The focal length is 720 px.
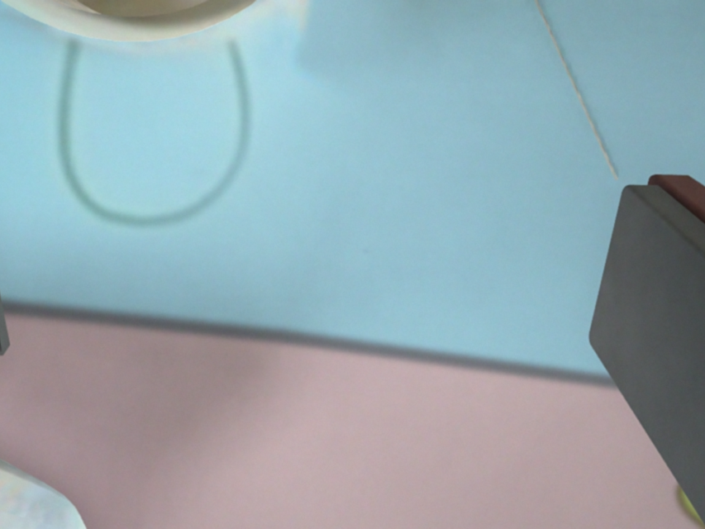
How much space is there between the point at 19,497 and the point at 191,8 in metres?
0.083

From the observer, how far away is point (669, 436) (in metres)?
0.061

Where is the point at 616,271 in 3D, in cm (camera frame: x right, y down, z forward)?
(2.6, 0.1, 7.2)

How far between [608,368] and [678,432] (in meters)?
0.014

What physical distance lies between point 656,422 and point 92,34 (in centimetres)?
10.5

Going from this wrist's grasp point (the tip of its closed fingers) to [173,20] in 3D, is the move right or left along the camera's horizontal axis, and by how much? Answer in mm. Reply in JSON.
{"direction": "left", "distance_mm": 26}

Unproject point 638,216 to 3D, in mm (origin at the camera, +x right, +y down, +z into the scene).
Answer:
(26, -4, 67)

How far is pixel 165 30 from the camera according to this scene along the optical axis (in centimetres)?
12.3

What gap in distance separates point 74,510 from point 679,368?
85 mm

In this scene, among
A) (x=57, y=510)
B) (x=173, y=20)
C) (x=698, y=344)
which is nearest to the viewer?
(x=698, y=344)

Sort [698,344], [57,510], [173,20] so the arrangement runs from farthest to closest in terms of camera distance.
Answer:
[173,20] > [57,510] > [698,344]

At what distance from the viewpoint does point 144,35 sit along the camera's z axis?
12.3 centimetres

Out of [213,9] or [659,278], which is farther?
[213,9]

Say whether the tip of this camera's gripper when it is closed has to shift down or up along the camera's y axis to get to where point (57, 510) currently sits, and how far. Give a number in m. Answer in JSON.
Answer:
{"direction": "down", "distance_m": 0.036}

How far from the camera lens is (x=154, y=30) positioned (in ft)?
0.403

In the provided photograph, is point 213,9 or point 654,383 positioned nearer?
point 654,383

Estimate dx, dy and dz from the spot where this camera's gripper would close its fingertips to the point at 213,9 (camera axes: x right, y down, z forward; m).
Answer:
(-0.019, -0.044, 0.052)

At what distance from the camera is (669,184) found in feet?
0.225

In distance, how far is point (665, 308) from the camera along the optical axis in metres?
0.062

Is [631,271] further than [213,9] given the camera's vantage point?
No

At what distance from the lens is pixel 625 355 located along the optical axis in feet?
0.228

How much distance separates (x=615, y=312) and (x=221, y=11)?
0.283 feet

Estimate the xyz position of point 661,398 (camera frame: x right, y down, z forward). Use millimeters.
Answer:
(26, 11, 62)

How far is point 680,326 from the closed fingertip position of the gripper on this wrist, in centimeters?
3.4

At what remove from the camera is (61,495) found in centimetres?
10.5

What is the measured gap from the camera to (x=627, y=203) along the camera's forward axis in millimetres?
69
